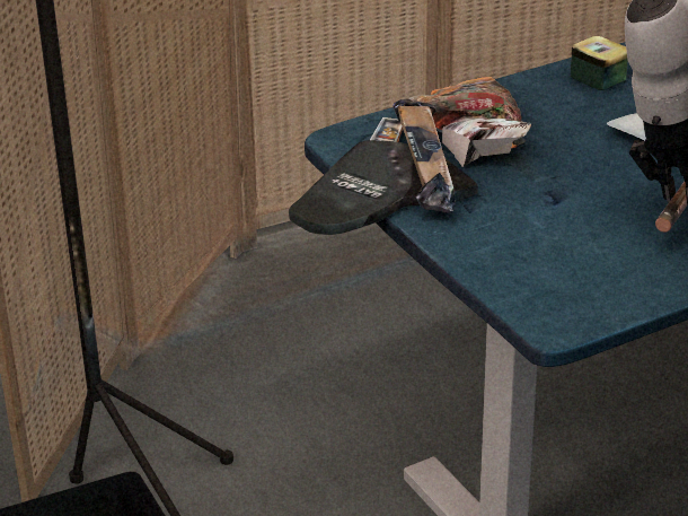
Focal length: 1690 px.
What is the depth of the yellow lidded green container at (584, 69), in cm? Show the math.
Actual size ≈ 9.4 cm
Edges: (570, 71), (625, 75)
Apparent size = √((625 - 570)² + (75 - 71)²) = 55 px
Distance from the camera = focal length × actual size / apparent size = 1690 × 9.4 / 55 = 288.8 cm
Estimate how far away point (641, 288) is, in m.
2.38
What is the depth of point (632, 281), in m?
2.39
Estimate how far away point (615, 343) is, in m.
2.30
